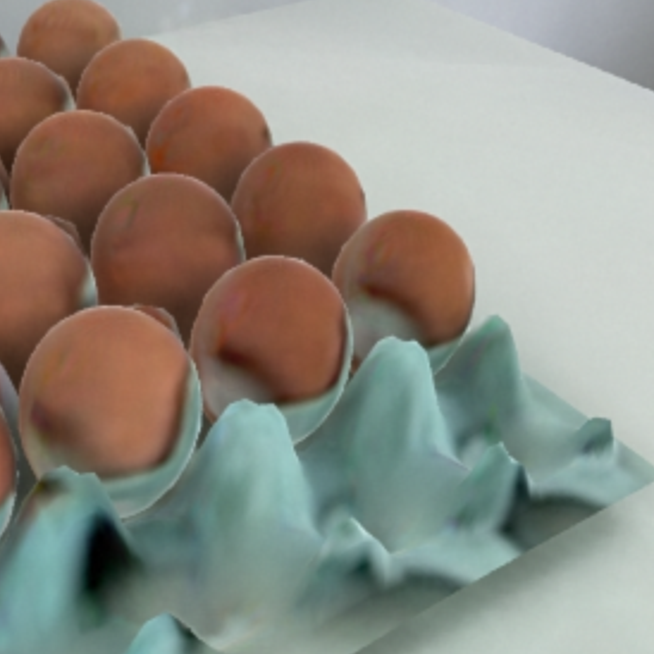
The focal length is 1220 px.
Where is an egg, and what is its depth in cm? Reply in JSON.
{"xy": [113, 387], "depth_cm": 27.8}
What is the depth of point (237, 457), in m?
0.291
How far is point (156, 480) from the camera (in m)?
0.290
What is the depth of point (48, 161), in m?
0.367
